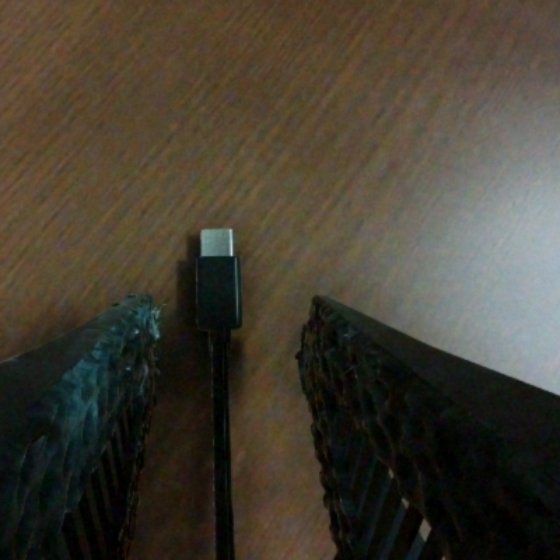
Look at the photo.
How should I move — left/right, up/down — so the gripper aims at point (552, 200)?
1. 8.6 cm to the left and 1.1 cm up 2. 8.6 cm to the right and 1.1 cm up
2.

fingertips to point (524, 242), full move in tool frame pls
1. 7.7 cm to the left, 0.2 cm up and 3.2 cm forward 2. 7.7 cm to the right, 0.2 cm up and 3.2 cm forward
2.

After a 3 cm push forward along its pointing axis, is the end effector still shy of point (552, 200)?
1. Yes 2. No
1.

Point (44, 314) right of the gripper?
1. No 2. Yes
1.

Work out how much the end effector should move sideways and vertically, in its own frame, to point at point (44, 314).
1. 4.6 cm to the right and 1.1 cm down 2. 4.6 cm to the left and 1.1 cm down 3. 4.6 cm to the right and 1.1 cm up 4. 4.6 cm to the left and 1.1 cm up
2.

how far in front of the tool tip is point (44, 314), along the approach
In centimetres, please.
1.8 cm

